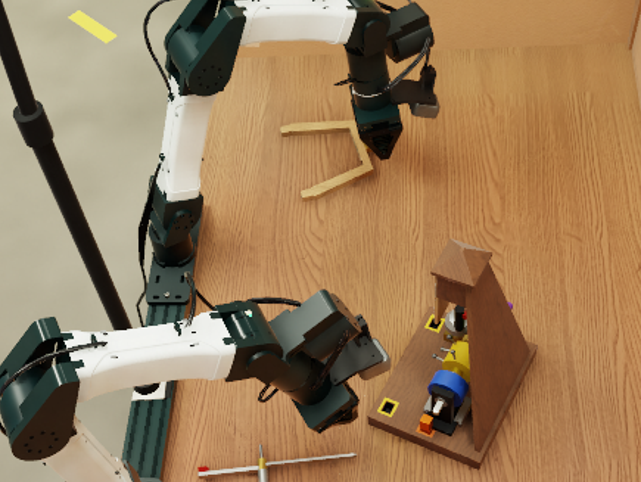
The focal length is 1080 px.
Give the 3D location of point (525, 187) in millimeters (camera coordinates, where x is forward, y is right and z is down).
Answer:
(1801, 333, -85)

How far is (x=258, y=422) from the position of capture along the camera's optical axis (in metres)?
1.550

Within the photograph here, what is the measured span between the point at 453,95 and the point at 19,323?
127.7 centimetres

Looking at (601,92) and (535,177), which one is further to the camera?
(601,92)

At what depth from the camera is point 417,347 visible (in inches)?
62.41

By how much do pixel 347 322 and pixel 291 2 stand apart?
1.616ft

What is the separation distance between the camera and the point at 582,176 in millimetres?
1808

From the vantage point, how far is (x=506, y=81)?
1.966 meters

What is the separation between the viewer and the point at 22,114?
1.149 meters

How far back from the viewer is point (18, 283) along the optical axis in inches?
107.00

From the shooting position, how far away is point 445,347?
5.189ft

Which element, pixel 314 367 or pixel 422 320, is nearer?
pixel 314 367

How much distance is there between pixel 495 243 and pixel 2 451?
50.94 inches

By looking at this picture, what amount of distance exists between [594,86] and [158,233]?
819mm

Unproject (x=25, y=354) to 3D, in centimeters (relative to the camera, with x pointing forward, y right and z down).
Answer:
(109.8, -30.5, 11.7)

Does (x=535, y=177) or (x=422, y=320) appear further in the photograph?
(x=535, y=177)

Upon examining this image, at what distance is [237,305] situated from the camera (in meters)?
1.203
